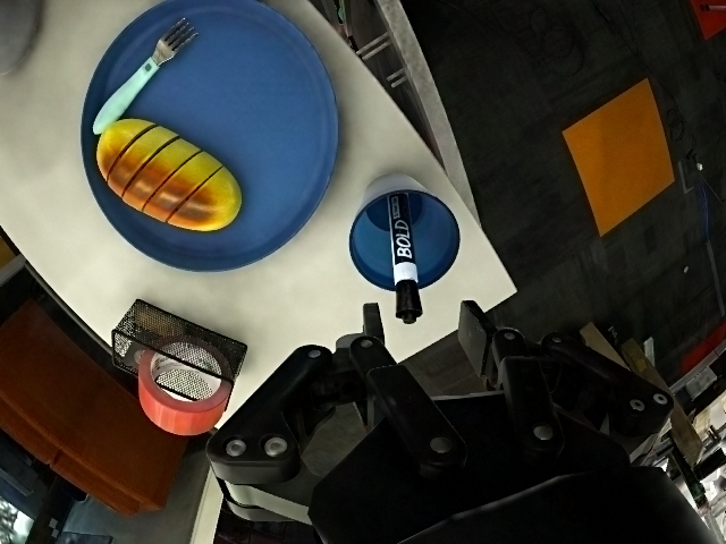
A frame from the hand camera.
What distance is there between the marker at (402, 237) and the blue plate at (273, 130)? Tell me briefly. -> Close to 13.7 cm.
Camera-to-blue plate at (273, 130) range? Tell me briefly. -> Roughly 26.2 cm from the viewpoint.
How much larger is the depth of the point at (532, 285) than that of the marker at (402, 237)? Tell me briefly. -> 135.1 cm.
